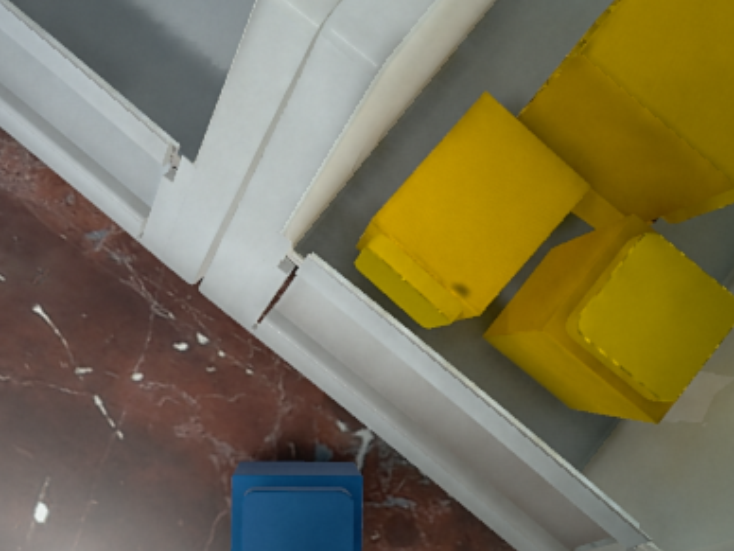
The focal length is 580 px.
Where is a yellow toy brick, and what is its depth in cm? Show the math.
Position in the image: (445, 275)
Edges: (395, 300), (539, 139)
Apparent size = √((539 − 395)² + (300 − 139)²) = 216 px
Actual size ≈ 4.8 cm
Depth = focal length × actual size / apparent size = 580 × 4.8 / 216 = 12.9 cm
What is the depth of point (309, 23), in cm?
8.4
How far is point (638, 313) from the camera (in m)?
0.118
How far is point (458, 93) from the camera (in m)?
0.161
